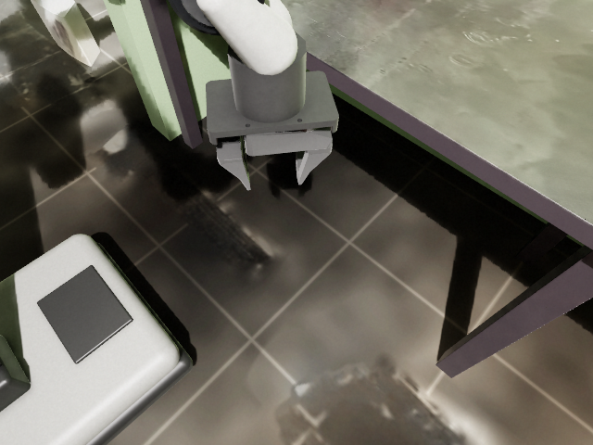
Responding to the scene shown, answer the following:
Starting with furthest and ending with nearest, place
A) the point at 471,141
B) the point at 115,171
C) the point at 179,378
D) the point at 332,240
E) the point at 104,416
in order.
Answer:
the point at 115,171
the point at 332,240
the point at 179,378
the point at 104,416
the point at 471,141

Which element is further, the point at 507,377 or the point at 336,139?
the point at 336,139

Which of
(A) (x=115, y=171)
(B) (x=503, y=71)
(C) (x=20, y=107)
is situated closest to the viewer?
(B) (x=503, y=71)

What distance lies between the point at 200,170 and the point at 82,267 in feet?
1.83

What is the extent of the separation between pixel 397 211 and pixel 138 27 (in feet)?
3.19

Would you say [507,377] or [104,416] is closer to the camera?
[104,416]

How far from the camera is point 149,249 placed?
4.085 feet

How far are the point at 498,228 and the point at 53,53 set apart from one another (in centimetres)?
198.4

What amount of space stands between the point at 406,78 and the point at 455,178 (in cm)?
93.0

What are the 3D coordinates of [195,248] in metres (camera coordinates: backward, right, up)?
(-1.250, -0.320, -0.084)

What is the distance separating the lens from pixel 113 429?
0.89 meters

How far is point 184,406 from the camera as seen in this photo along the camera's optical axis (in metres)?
1.01

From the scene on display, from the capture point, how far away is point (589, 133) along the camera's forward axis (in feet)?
1.73

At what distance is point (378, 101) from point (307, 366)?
75.4cm

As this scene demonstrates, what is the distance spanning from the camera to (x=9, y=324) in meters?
0.92

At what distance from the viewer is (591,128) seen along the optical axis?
1.748ft

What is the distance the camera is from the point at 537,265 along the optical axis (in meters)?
1.24

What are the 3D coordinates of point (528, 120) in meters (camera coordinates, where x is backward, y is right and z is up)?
(-0.539, 0.310, 0.135)

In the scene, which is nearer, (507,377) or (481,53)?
(481,53)

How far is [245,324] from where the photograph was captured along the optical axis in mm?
1123

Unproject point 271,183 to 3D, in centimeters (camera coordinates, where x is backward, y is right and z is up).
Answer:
(-139.5, -8.7, 13.8)

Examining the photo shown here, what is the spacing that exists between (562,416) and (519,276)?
0.38 meters

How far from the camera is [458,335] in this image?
112.1 centimetres
